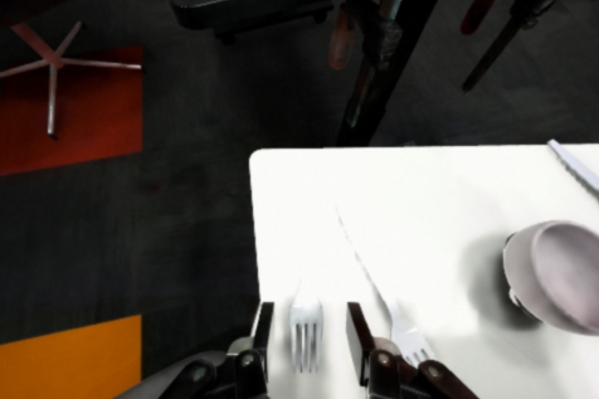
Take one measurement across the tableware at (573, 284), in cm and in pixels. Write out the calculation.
Real size ~ 7.5 cm
Edge pixels: (573, 221), (573, 333)
Size in the image = 333 - 221 = 112 px
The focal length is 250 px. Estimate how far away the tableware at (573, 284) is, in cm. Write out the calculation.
Depth = focal length * real size / size in the image = 250 * 7.5 / 112 = 16.7 cm
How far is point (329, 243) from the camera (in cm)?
21.5
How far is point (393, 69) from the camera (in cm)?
46.2
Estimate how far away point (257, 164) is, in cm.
24.1
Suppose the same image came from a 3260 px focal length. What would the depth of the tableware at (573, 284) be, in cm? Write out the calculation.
Depth = focal length * real size / size in the image = 3260 * 7.5 / 112 = 218.3 cm
